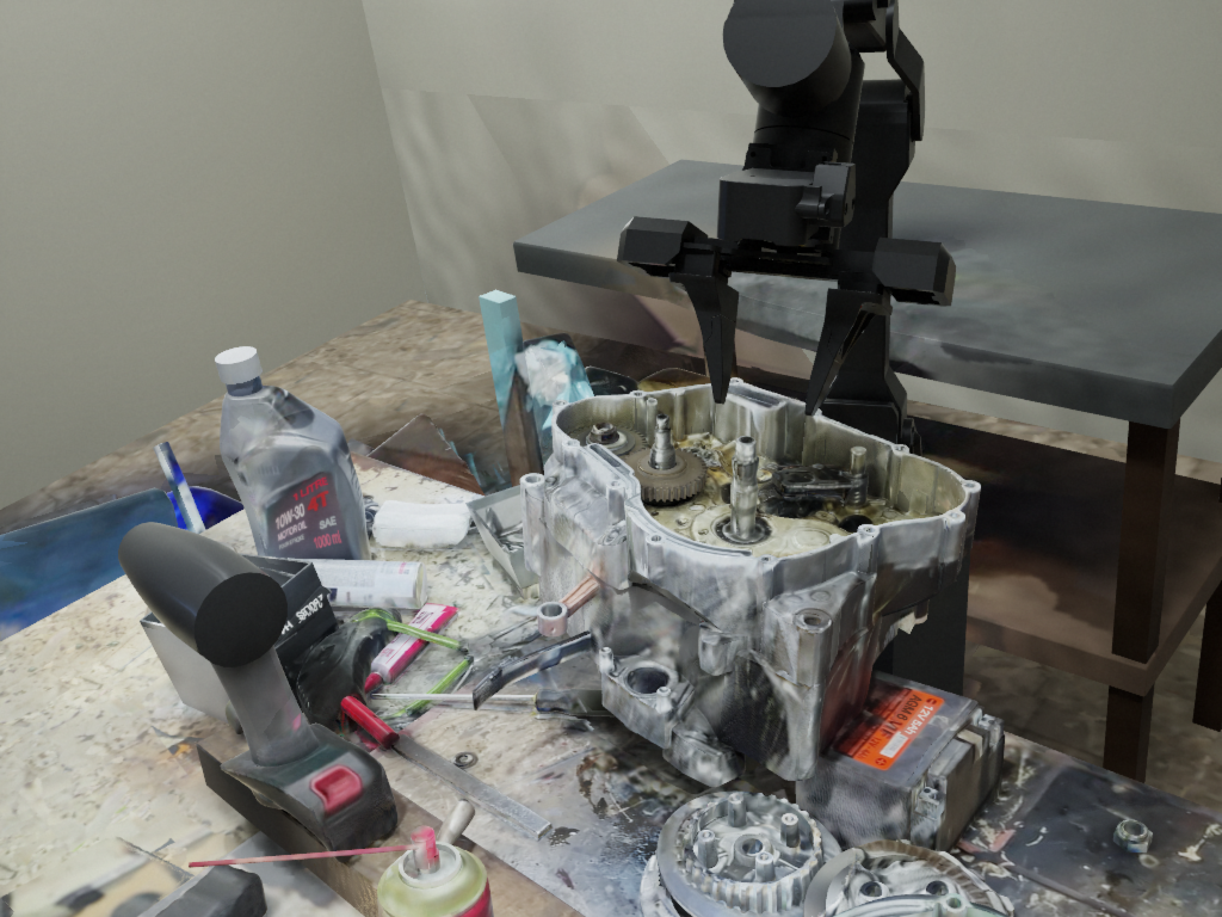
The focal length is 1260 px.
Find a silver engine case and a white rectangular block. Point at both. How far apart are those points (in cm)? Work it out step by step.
Silver engine case: pixel (765, 652), depth ≈ 74.7 cm
White rectangular block: pixel (409, 529), depth ≈ 118.5 cm
Offset across the image ≈ 28.4 cm
Depth offset = 118.5 − 74.7 = 43.8 cm
Total distance = √(offset across the image² + depth offset²) = √(28.4² + 43.8²) = 52.2 cm
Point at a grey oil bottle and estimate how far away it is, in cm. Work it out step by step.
Location: (292, 442)
Edges: (238, 494), (352, 460)
Span in pixels = √((352 − 238)² + (494 − 460)²) = 119 px
Actual span ≈ 10.4 cm
Distance from the camera = focal length × actual span / span in pixels = 1260 × 10.4 / 119 = 110.1 cm
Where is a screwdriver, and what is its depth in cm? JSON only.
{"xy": [544, 699], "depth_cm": 93.9}
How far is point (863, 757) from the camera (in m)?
0.777
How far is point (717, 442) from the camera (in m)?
0.930
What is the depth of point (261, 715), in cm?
74.7
